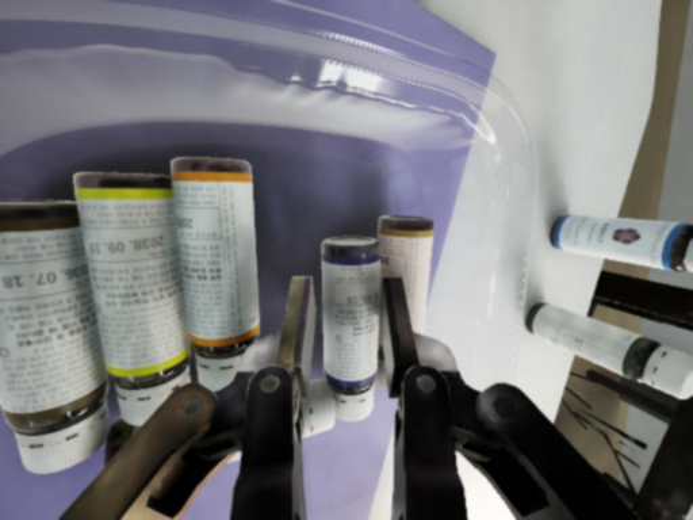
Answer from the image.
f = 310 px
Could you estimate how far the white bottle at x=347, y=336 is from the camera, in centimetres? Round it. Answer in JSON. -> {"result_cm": 12}
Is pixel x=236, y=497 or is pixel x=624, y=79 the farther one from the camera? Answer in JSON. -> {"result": "pixel x=624, y=79"}
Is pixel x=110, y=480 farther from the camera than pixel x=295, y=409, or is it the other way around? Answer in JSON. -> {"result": "pixel x=295, y=409"}
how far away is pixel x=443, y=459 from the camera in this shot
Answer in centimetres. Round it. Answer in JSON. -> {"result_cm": 7}
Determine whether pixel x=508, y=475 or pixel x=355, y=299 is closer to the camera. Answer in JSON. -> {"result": "pixel x=508, y=475"}
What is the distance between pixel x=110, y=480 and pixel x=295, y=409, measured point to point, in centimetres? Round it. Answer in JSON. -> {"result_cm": 4}
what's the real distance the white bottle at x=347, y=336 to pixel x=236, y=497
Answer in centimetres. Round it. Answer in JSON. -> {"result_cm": 7}
